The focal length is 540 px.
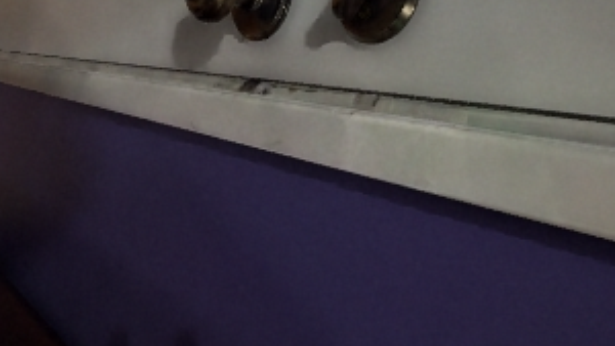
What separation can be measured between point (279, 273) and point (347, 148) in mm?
125

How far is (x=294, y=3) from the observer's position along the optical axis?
0.388 meters

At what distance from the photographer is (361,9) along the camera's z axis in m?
0.332

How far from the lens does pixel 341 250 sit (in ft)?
1.190

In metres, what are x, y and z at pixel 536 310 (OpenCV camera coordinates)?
(0.111, 0.067, 0.276)

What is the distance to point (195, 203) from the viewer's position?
48.0 centimetres

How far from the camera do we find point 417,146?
29.6 centimetres

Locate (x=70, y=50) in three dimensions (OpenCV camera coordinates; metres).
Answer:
(-0.305, -0.159, 0.670)

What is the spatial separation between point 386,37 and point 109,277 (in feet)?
1.427

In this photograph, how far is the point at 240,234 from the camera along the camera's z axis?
0.436 m

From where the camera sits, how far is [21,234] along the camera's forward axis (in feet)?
2.664

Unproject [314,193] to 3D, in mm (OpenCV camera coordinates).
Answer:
(4, 13, 378)

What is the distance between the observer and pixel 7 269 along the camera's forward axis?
0.864m

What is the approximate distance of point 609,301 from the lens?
25.4cm
